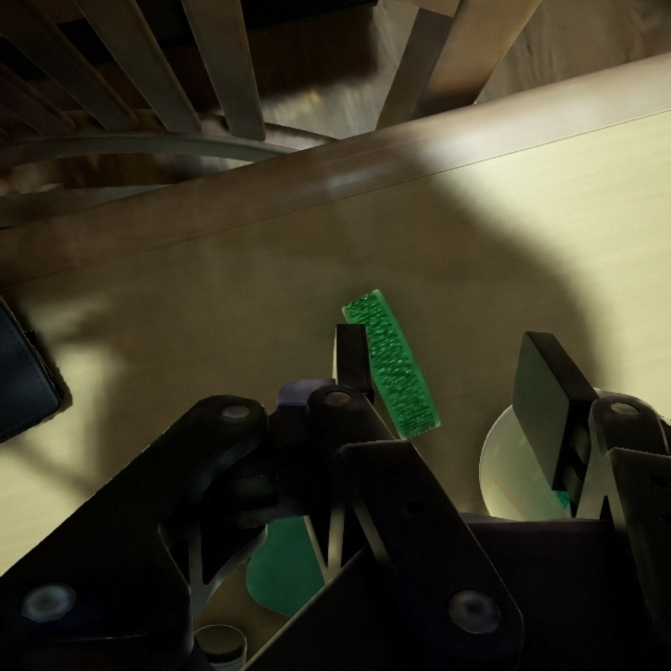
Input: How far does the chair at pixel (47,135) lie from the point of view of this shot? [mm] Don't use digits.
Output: Four hundred ninety-two millimetres
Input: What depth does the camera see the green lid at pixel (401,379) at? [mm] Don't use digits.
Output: Two hundred fifty-five millimetres
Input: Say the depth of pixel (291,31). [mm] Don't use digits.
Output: One thousand twenty-five millimetres
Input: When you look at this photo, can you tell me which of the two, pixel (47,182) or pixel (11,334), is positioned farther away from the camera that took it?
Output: Pixel (47,182)
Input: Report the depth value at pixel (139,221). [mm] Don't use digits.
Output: Three hundred one millimetres
